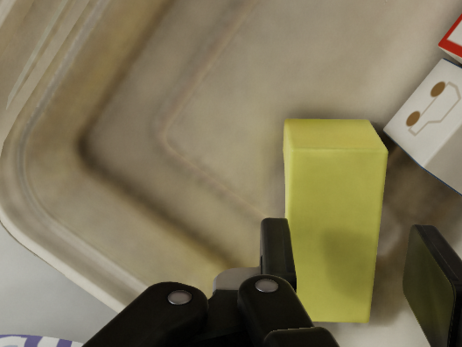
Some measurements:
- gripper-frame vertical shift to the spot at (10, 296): Down: 0.043 meters.
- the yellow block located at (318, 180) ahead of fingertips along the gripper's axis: 0.007 meters.
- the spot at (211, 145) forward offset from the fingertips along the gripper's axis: 0.035 meters.
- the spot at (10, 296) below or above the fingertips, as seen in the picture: Below.
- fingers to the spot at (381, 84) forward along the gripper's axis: 0.035 meters.
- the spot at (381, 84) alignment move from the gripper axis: Right: 0.016 meters, up: 0.043 meters.
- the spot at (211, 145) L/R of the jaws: Left.
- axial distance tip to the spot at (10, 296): 0.042 meters.
